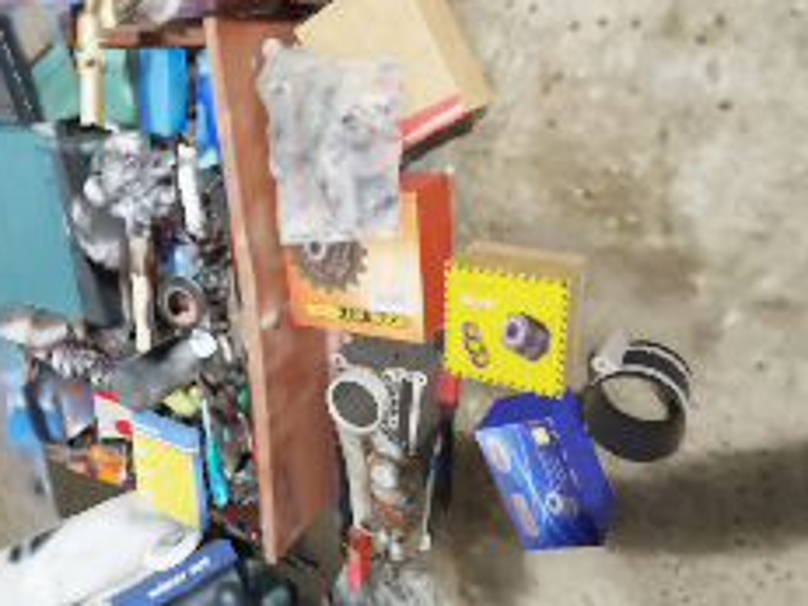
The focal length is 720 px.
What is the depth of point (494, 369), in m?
0.717
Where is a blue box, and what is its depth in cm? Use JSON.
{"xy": [554, 474], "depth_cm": 73.4}
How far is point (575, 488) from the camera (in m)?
0.728
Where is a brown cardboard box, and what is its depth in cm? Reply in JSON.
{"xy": [407, 29], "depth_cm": 64.8}
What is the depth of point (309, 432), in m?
0.908
